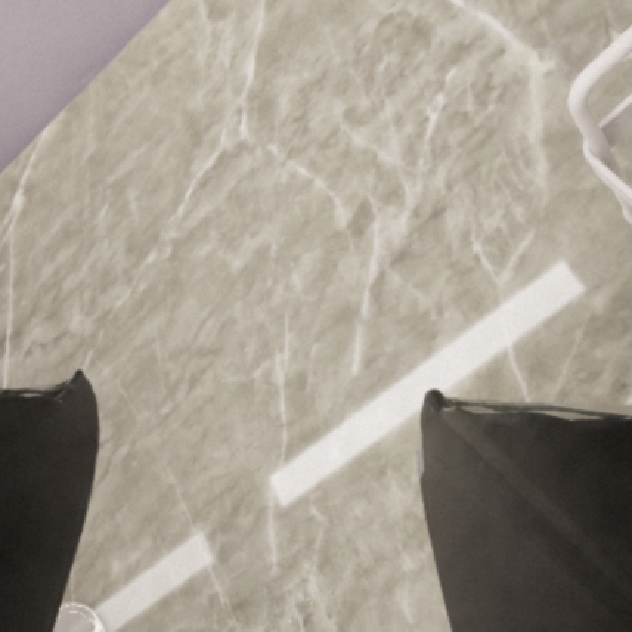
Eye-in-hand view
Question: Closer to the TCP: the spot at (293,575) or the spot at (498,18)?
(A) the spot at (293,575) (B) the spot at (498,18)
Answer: (A)

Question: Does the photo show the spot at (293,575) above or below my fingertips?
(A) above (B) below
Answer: (B)

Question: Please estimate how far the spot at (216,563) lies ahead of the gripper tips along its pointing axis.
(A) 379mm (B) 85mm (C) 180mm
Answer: (C)

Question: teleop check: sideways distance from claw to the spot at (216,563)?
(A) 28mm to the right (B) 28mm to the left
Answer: (B)

